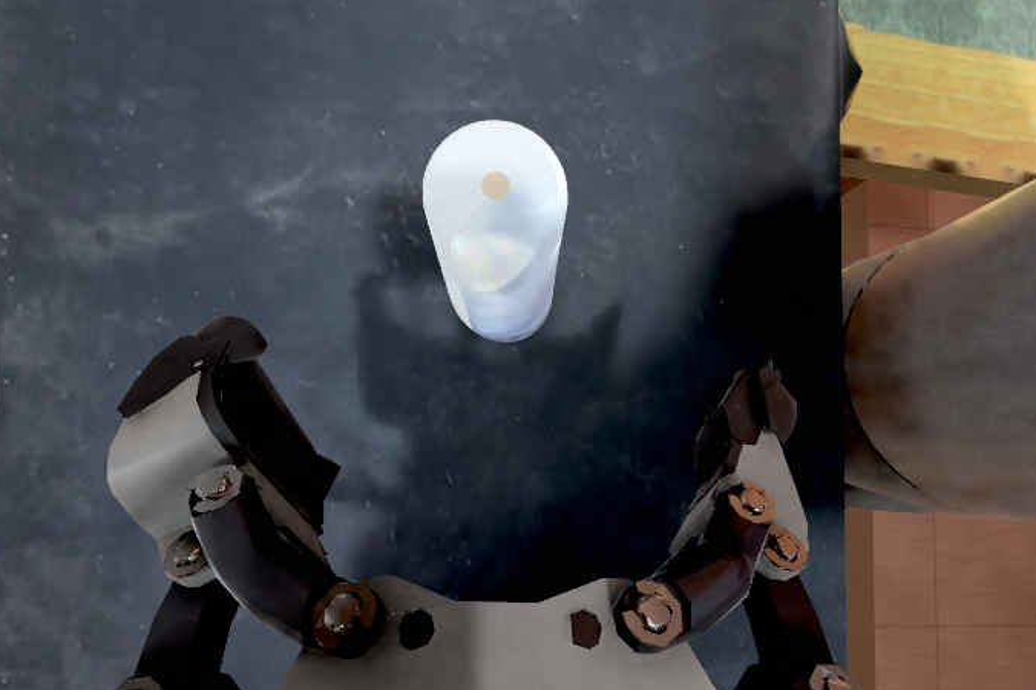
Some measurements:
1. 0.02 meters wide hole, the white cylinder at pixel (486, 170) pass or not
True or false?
False
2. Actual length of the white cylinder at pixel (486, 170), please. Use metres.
0.100 meters
